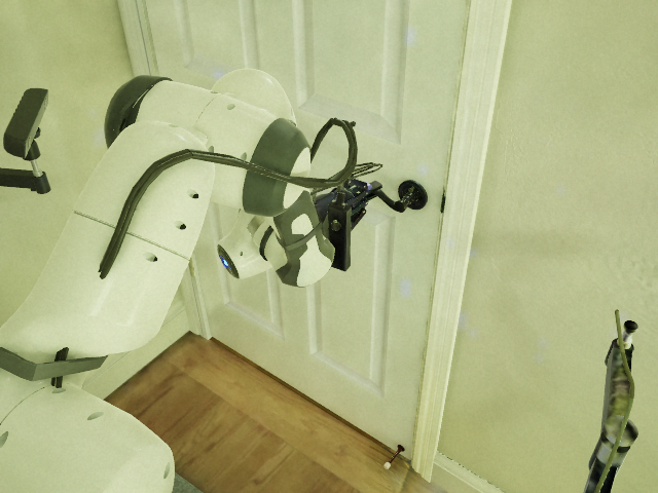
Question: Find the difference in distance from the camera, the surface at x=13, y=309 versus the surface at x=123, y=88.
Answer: Roughly 0.971 metres.

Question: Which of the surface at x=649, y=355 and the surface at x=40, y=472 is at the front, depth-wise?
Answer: The surface at x=40, y=472.

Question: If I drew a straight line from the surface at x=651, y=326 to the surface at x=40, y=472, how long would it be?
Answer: Roughly 0.982 metres.

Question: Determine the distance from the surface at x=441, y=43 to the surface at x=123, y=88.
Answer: Roughly 0.599 metres.

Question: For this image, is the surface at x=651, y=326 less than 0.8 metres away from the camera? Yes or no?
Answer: No.

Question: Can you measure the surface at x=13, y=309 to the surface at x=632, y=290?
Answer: Roughly 1.415 metres.

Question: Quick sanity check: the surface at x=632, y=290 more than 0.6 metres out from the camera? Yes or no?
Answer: Yes.

